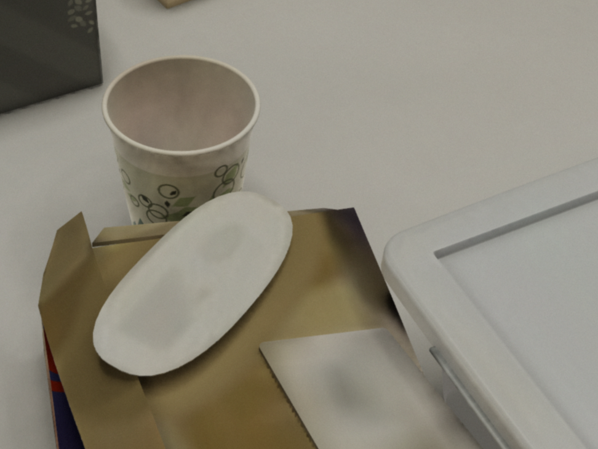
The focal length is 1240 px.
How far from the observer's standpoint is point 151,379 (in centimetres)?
57.7

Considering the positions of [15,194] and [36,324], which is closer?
[36,324]

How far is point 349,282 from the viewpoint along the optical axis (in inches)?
25.15

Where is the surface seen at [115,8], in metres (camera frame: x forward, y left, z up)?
(0.933, 0.138, 0.163)

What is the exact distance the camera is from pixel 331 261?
647mm

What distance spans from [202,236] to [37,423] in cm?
14.3

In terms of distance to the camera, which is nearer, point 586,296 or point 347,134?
point 586,296

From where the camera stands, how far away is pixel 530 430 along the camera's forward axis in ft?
1.771

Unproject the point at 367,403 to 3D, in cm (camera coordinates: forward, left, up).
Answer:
(58.1, -3.2, -8.4)

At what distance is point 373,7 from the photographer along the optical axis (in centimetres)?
95.2

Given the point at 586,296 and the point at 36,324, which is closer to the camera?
the point at 586,296

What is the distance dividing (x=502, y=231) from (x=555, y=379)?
91mm

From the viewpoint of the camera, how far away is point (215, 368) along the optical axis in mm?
588

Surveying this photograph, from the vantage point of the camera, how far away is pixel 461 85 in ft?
2.930

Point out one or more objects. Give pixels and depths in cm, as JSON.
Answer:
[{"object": "paper cup", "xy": [210, 121], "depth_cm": 74.4}]

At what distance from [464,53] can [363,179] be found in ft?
0.525

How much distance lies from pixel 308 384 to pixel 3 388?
7.84 inches

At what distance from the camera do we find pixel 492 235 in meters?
0.625
